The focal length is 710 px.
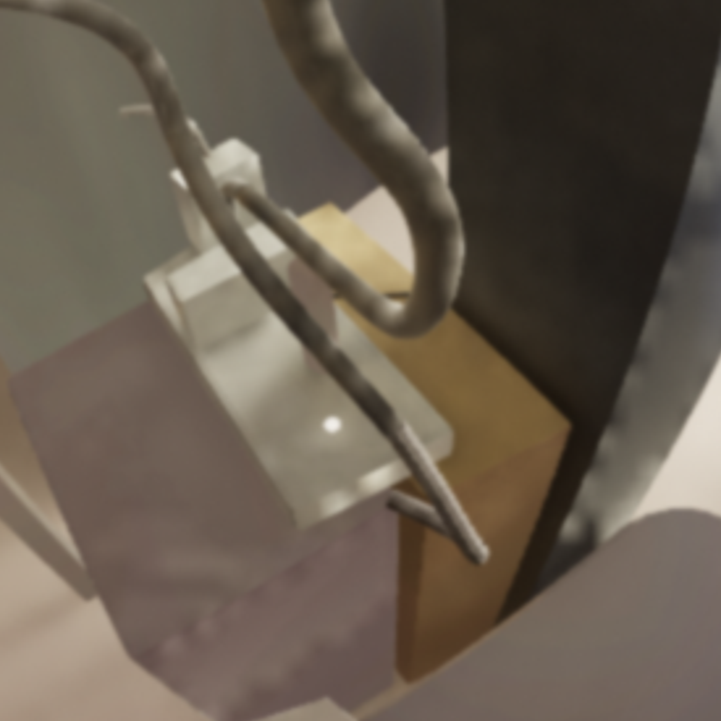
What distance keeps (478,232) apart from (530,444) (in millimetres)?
119

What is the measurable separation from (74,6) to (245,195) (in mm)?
107

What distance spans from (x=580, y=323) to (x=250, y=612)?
22.6 centimetres

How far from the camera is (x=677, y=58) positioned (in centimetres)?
21.9

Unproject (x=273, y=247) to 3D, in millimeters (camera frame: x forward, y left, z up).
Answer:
(388, 47, 62)

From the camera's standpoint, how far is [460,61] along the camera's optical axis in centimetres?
32.1

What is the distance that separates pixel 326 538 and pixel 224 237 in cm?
17.6

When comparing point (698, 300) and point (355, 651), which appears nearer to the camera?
point (698, 300)

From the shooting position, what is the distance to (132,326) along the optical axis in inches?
17.92

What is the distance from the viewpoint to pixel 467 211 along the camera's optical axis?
0.387 m

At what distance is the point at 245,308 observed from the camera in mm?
398

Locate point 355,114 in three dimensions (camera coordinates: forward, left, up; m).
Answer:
(0.096, 0.000, 0.034)

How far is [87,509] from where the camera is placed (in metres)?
0.371

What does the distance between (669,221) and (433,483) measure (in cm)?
14.4

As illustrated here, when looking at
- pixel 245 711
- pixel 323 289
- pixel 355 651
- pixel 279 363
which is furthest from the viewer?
pixel 355 651

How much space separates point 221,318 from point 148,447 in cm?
8.6

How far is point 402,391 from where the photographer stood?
376 mm

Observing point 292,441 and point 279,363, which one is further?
point 279,363

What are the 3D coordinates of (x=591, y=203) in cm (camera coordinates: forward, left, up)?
(30.0, -10.3, 6.8)

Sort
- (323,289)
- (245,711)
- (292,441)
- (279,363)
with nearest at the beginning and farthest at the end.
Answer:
(323,289) → (292,441) → (279,363) → (245,711)

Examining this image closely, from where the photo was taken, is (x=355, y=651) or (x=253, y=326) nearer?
(x=253, y=326)

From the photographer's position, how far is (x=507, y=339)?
421 mm

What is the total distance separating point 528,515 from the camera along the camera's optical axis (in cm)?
46.6
